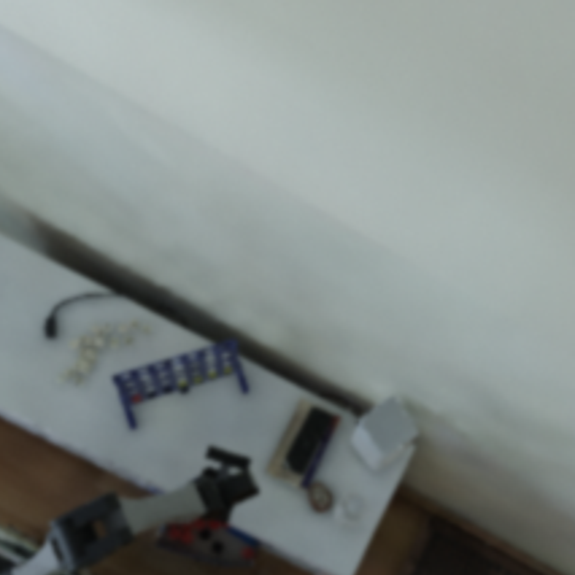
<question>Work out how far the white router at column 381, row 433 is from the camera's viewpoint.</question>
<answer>1.84 metres</answer>
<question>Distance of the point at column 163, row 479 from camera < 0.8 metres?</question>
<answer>nope</answer>
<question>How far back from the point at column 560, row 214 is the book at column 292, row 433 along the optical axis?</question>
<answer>0.99 metres</answer>
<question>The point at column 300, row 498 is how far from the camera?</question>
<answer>1.98 metres</answer>
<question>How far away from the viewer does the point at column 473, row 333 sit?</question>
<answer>1.42 metres</answer>
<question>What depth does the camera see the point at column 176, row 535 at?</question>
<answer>2.35 metres</answer>
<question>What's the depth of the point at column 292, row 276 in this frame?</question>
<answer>1.66 metres</answer>
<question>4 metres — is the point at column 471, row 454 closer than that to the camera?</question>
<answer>yep</answer>
